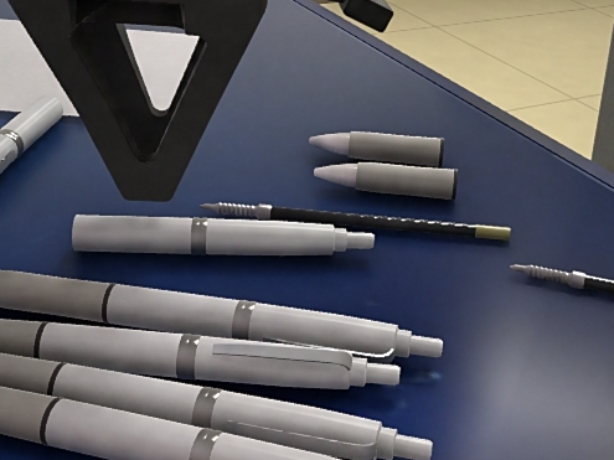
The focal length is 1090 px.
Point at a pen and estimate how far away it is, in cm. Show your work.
Position in the image: (333, 368)
Edges: (39, 343), (399, 375)
Span in the image = sqrt((399 - 39)^2 + (375 - 343)^2) = 361 px
Real span ≈ 9.6 cm
Distance = focal length * real span / span in the image = 1090 * 9.6 / 361 = 29.0 cm
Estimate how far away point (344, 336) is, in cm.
30.5
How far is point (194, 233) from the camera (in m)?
0.349
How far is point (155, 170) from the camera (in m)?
0.323
